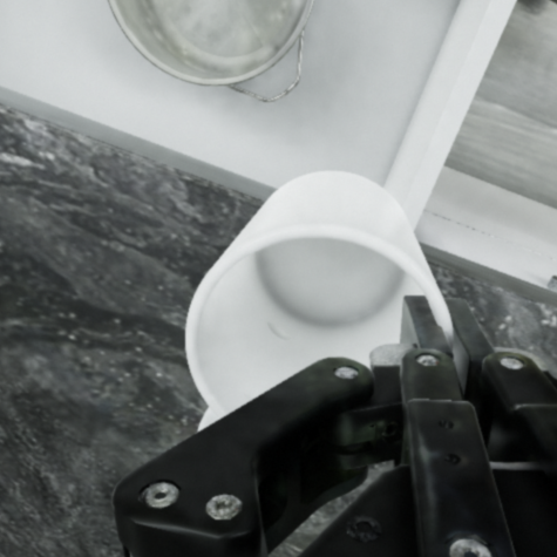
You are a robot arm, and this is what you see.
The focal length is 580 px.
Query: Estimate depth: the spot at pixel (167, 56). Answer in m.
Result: 0.375 m.
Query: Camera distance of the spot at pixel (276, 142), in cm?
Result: 41.5 cm.
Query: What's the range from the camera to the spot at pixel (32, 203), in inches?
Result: 10.2 in.
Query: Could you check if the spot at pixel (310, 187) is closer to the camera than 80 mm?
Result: No.
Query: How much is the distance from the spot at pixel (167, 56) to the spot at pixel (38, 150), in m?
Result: 0.153 m.
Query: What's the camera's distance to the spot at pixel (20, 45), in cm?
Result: 41.2 cm.
